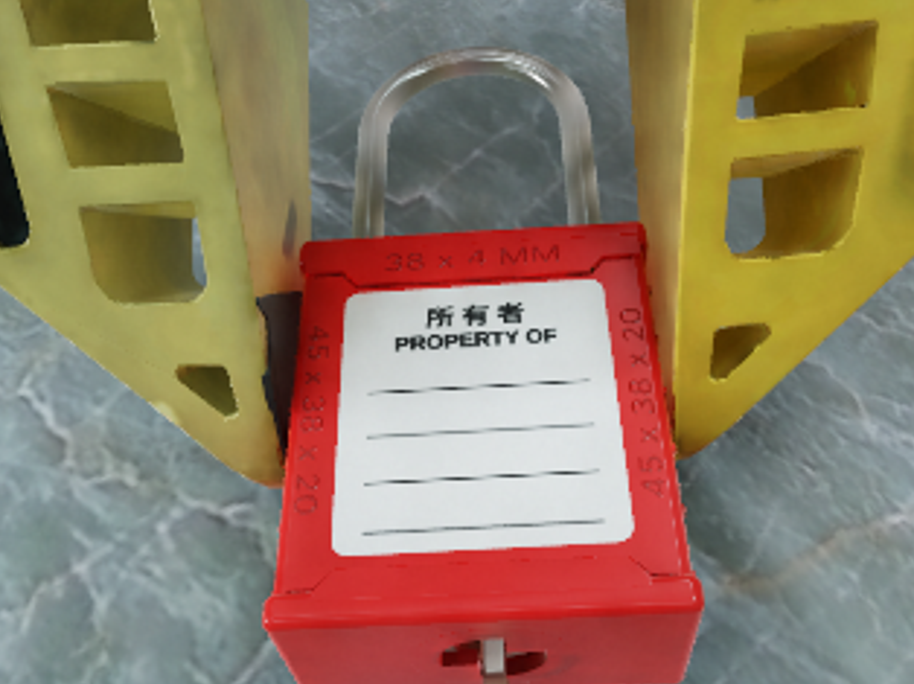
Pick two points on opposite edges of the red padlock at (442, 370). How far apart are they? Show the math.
True span: about 3.6 cm
Edge pixels: (294, 377), (660, 362)
Span in the image = sqrt((660 - 294)^2 + (377 - 362)^2) = 366 px
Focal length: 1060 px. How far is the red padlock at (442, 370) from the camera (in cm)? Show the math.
Depth = focal length * true span / span in the image = 1060 * 3.6 / 366 = 10.4 cm
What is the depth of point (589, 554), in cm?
9.2
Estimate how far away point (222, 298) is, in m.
0.097
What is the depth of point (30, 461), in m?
0.141
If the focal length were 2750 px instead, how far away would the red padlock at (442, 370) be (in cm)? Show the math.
Depth = focal length * true span / span in the image = 2750 * 3.6 / 366 = 27.0 cm
